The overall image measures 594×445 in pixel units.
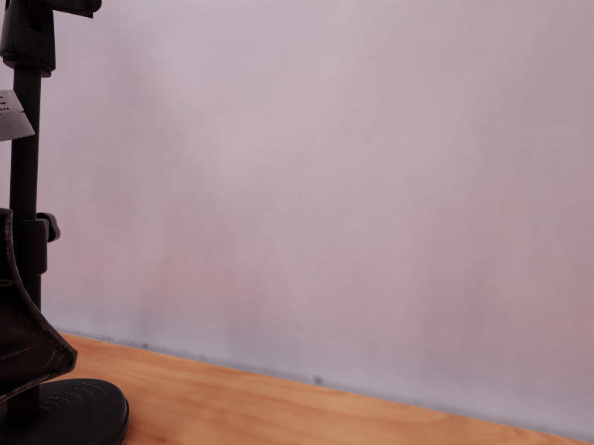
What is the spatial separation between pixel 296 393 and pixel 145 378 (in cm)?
14.5

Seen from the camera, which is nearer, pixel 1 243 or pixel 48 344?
pixel 1 243

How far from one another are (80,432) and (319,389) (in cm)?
17.8

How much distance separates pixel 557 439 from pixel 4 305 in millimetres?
376

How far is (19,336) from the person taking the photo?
0.524 feet

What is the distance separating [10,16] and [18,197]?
10.0 cm

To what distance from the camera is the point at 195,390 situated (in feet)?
0.809

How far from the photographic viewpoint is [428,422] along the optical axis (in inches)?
8.53

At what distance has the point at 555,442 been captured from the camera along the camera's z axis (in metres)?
0.201

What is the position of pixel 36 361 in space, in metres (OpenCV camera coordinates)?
(-0.160, 0.086, 0.169)

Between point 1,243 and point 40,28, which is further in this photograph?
point 40,28

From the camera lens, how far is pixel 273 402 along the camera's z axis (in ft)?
0.766

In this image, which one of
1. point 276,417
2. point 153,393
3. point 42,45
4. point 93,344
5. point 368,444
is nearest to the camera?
point 42,45

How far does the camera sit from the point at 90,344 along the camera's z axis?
325mm

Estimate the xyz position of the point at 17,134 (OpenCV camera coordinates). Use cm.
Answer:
(-14.5, -4.6, 14.2)

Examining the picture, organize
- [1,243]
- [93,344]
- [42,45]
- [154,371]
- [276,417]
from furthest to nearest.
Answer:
[93,344]
[154,371]
[276,417]
[42,45]
[1,243]

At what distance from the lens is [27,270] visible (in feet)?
0.541

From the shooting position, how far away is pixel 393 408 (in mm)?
232

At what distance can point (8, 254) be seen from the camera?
0.454 feet

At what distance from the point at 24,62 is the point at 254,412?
28.0 cm

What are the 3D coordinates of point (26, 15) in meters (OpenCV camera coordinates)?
(-0.152, -0.117, 0.155)

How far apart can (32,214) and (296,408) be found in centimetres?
23.5
